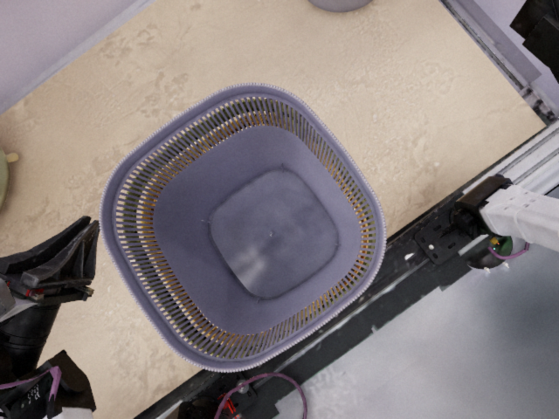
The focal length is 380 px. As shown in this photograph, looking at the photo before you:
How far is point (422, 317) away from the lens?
702 millimetres

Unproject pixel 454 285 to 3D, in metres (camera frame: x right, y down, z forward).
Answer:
(0.324, 0.142, 0.702)

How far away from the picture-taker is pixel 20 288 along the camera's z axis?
0.42 m

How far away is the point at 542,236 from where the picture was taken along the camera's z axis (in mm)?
469

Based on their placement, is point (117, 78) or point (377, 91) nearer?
point (377, 91)

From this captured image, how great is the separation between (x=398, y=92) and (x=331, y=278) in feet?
1.46

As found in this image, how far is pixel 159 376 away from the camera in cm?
74.5

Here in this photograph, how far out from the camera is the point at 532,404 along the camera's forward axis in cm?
67.0

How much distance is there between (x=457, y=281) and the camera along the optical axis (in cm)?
70.3

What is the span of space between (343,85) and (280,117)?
0.38 metres

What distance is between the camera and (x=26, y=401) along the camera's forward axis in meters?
0.44

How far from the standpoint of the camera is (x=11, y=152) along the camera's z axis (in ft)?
2.70

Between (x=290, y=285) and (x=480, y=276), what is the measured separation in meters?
0.36

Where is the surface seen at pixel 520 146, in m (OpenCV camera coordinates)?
(0.465, -0.122, 0.733)

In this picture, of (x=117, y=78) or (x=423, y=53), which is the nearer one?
(x=423, y=53)

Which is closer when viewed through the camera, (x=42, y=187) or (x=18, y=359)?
(x=18, y=359)

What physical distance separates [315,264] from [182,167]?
0.948 ft

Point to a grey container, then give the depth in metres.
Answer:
(253, 253), 0.655 metres
